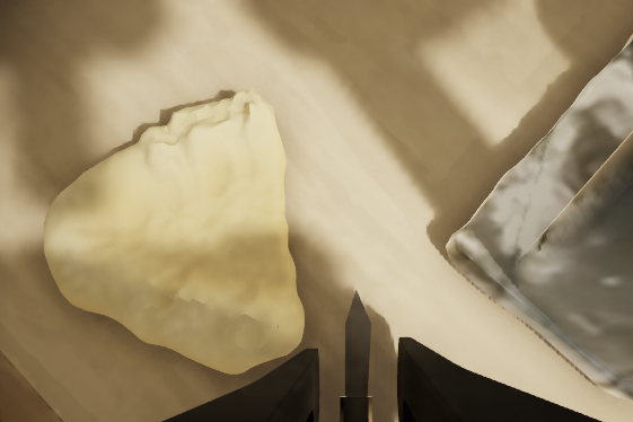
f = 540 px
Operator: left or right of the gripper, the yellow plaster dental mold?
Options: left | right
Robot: left
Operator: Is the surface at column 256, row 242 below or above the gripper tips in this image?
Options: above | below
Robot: above
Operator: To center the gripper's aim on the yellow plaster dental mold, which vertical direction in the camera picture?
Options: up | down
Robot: up
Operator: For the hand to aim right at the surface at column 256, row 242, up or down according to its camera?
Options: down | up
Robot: up
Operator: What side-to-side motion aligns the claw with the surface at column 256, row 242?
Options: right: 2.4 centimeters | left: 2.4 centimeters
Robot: left: 2.4 centimeters
